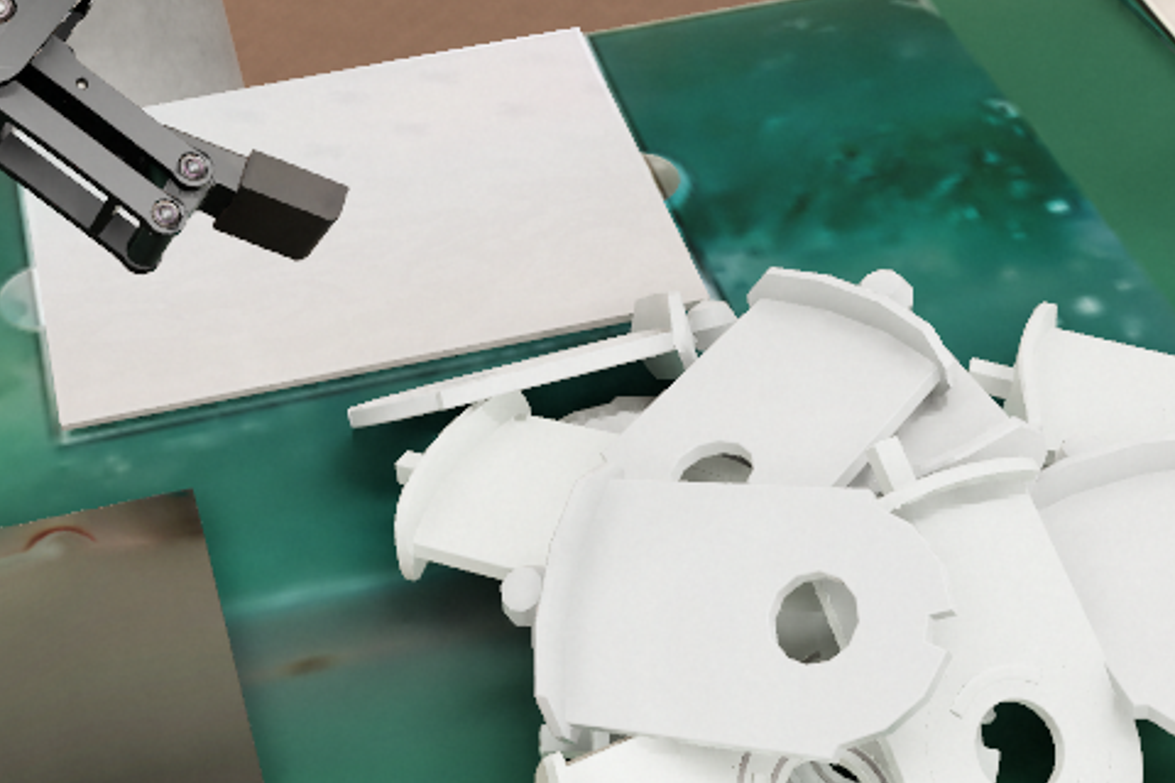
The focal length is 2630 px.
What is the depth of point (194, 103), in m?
0.786
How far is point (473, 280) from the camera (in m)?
0.710
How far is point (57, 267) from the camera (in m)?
0.725
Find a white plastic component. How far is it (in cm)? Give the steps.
Pixel: (649, 595)
Edge pixels: (502, 596), (932, 629)
Size in the image = sqrt((932 - 502)^2 + (629 - 596)^2) = 431 px
Physical size ≈ 9.3 cm
Depth = focal length * physical size / size in the image = 2630 * 9.3 / 431 = 56.7 cm
